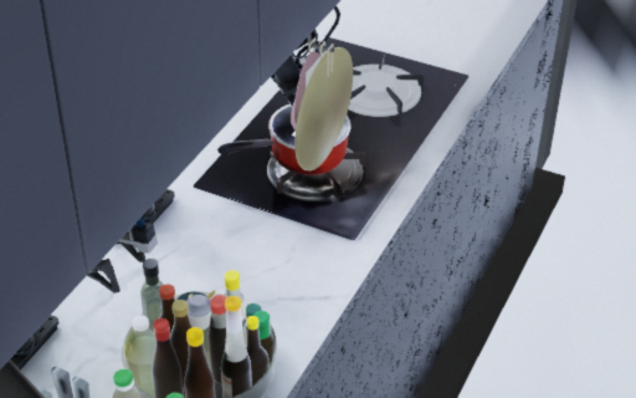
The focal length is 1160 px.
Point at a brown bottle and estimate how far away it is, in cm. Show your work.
Position in the image: (204, 383)
Opposite edges: (185, 372), (210, 370)
Size in the image = sqrt((210 - 185)**2 + (372 - 370)**2) = 25 px
Physical size ~ 4.7 cm
Depth = focal length * physical size / size in the image = 1160 * 4.7 / 25 = 218.1 cm
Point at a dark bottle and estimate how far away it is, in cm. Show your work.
Position in the image: (165, 367)
Opposite edges: (151, 369), (180, 366)
Size in the image = sqrt((180 - 151)**2 + (369 - 366)**2) = 29 px
Physical size ~ 5.2 cm
Depth = focal length * physical size / size in the image = 1160 * 5.2 / 29 = 208.0 cm
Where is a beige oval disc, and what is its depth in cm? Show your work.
Position in the image: (322, 101)
Opposite edges: (303, 169), (343, 48)
Size in the image = sqrt((343 - 303)**2 + (169 - 48)**2) = 127 px
Physical size ~ 22.2 cm
Depth = focal length * physical size / size in the image = 1160 * 22.2 / 127 = 202.8 cm
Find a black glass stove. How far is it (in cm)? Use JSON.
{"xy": [391, 153], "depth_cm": 287.1}
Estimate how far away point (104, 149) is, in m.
1.372
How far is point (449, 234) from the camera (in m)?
3.168
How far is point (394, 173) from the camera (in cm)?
281.1
